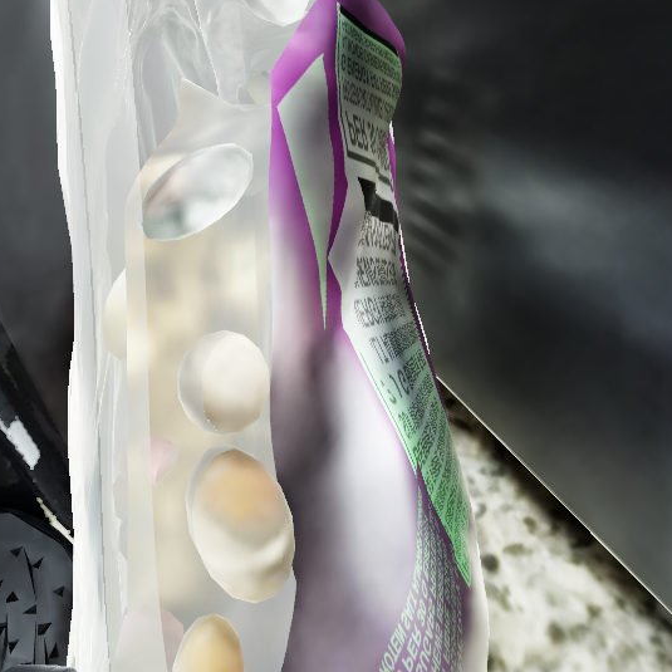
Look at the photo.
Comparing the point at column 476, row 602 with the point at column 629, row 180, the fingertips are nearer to the point at column 476, row 602.
